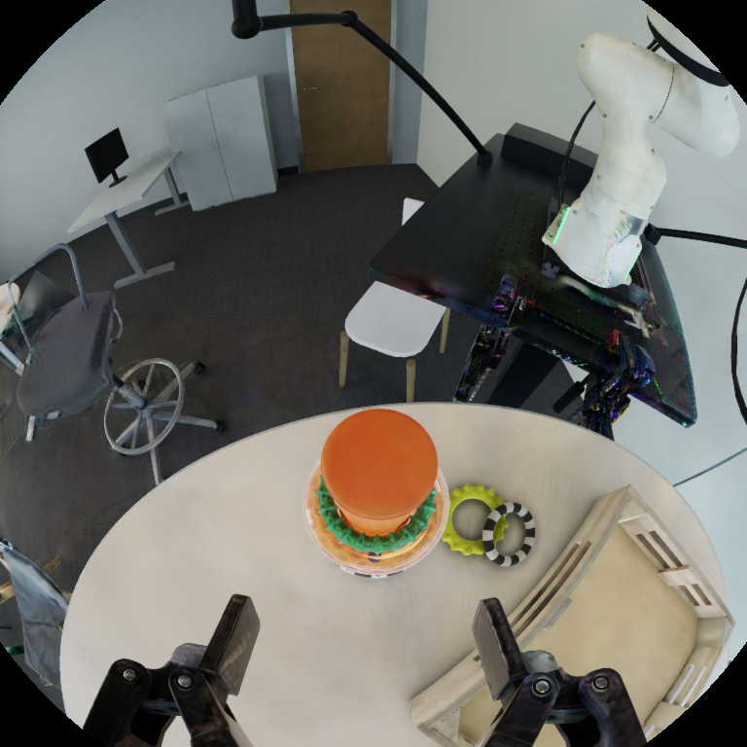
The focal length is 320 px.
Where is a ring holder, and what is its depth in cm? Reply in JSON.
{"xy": [376, 494], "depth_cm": 9.6}
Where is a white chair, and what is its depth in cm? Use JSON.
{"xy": [408, 315], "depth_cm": 121.4}
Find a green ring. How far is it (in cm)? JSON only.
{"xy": [375, 544], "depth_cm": 13.9}
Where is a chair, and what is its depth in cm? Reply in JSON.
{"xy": [73, 349], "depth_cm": 77.9}
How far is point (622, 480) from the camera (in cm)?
27.2
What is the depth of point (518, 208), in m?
0.591
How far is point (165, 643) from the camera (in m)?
0.181
